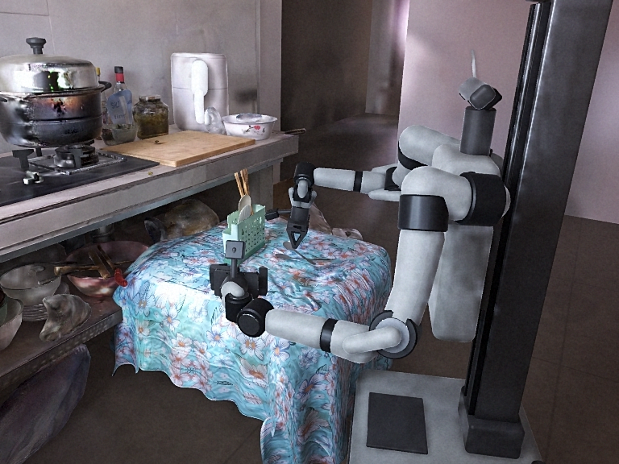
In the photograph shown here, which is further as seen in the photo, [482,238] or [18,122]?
[18,122]

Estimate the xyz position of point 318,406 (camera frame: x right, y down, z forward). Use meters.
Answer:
(0.025, 0.476, 1.368)

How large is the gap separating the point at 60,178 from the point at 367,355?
0.969 metres

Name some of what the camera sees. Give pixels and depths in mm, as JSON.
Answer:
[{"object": "pink basin", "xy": [93, 265], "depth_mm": 1602}, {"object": "steamer pot", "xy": [56, 86], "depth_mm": 1340}, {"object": "wooden cutting board", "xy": [197, 150], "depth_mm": 1712}, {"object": "enamel basin", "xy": [261, 126], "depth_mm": 1977}]

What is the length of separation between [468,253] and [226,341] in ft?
2.348

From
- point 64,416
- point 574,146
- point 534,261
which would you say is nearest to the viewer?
point 574,146

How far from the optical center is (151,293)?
58.66 inches

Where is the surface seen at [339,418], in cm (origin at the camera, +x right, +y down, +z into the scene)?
(8.4, 52.0, 139.8)

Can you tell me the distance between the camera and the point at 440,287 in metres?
1.076

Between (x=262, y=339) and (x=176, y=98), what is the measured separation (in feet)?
4.095

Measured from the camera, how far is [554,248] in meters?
1.033

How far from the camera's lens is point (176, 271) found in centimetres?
153.9

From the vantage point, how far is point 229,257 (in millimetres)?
1109

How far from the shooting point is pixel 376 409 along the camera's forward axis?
4.419ft

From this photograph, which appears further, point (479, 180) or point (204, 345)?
point (204, 345)

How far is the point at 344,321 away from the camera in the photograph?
37.33 inches

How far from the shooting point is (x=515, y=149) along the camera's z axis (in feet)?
3.229

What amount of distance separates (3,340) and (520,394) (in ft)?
4.321
